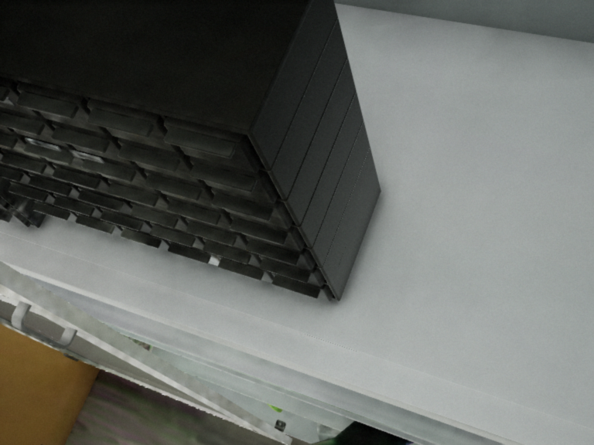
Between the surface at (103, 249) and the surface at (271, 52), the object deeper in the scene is the surface at (103, 249).
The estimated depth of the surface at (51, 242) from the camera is 776 mm.
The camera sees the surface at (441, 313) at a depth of 648 mm.
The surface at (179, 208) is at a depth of 550 mm.
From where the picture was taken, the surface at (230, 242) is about 577 mm away.
